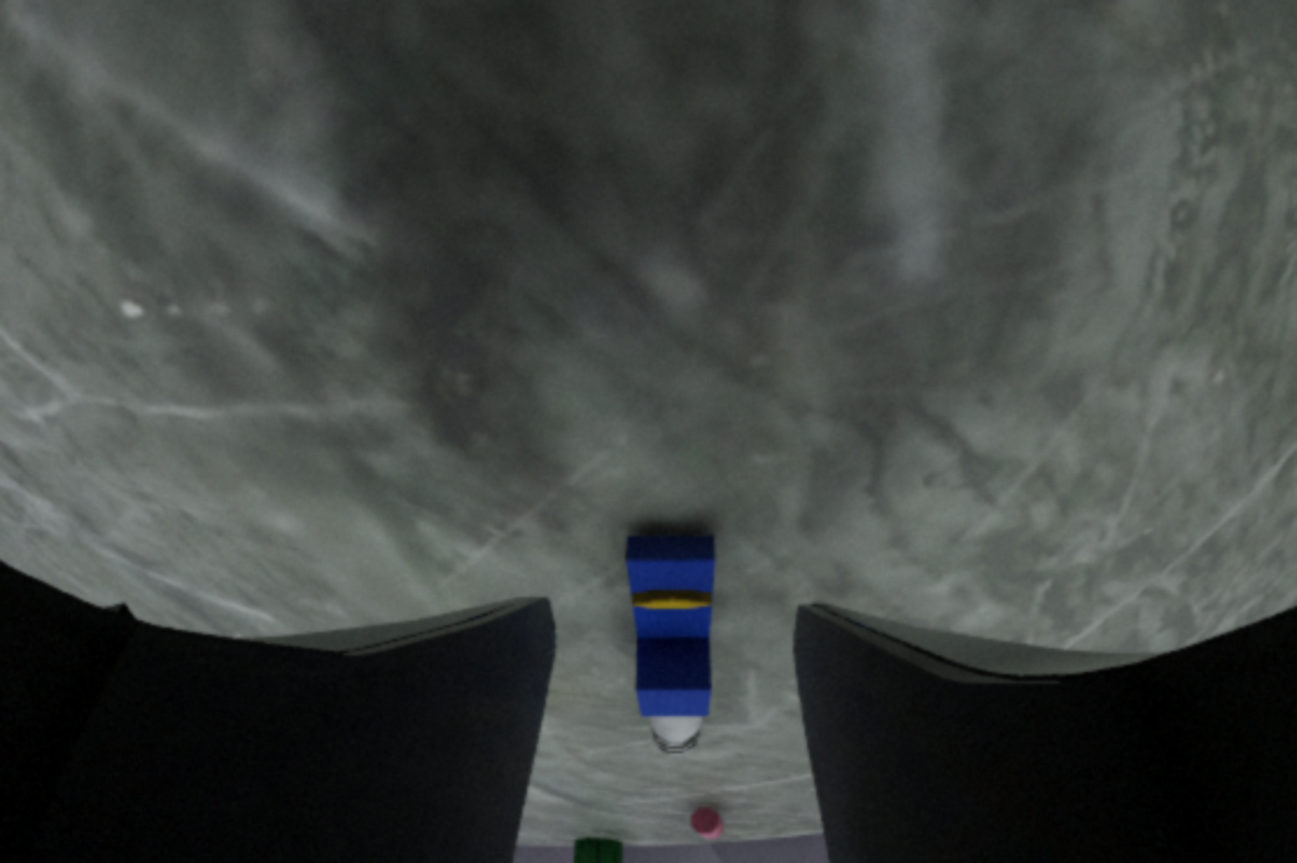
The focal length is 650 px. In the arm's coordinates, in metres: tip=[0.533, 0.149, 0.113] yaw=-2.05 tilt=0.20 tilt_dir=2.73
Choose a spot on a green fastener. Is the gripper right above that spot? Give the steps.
Green fastener: pixel (600, 861)
Where the gripper would land: (666, 501)
Offset right in the picture ≈ -0.052 m
Offset up in the picture ≈ -0.325 m
Picture right, in the arm's axes = (cos(yaw), sin(yaw)) = (cos(-2.05), sin(-2.05)) = (-0.461, -0.887)
Picture up, in the arm's axes = (-sin(yaw), cos(yaw)) = (0.887, -0.461)
Move = offset right × picture right + offset up × picture up = -0.052 × (-0.461, -0.887) + (-0.325) × (0.887, -0.461) = (-0.264, 0.196) m
New position = tip + move = (0.533, 0.149) + (-0.264, 0.196) = (0.269, 0.345) m
Length of the move = √((-0.264)² + 0.196²) = 0.329 m
Lined up (within 0.02 m)? 0.329 ≥ 0.02, so no
